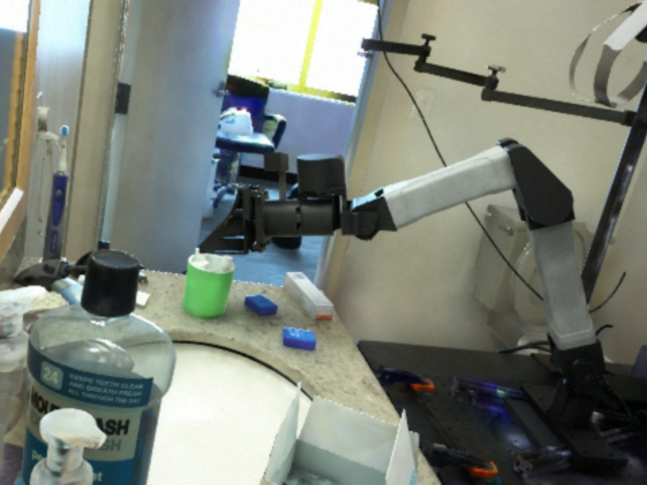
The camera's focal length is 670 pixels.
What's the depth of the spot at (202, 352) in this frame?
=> approximately 103.3 cm
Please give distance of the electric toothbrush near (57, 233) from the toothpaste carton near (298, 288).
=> approximately 42.6 cm
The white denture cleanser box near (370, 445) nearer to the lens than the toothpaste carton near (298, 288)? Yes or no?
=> yes
